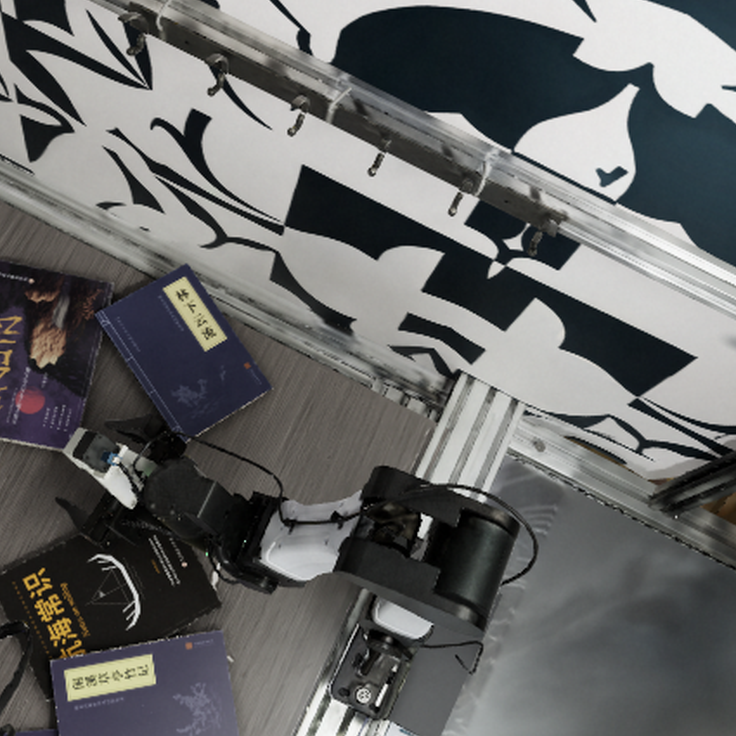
The Euclidean distance from the dark blue book at (184, 686) to the spot at (7, 225) measures 2 ft.
The distance between the camera and the spot at (437, 471) comes out to 4 ft.
The estimated depth of the dark blue book at (184, 686) from the camera is 4 ft.
The camera is separated from the spot at (309, 406) by 4 ft.
